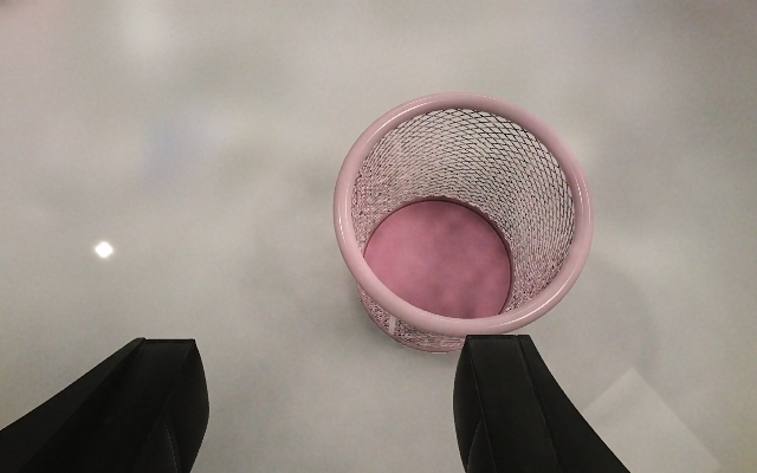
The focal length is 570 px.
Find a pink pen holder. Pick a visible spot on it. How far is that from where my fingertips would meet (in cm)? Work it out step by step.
Where the fingertips would meet: at (332, 375), depth ≈ 11.6 cm
Pink pen holder: at (439, 282), depth ≈ 27.8 cm
Ahead = object depth − fingertip depth = 27.8 − 11.6 = 16.2 cm
Right of the fingertips ≈ 3.9 cm
Down from the fingertips ≈ -0.6 cm
Total distance = √(ahead² + right² + down²) = √(16.2² + 3.9² + (-0.6)²) = 16.7 cm
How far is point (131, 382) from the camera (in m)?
0.099
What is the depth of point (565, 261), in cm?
18.6
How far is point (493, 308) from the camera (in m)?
0.274
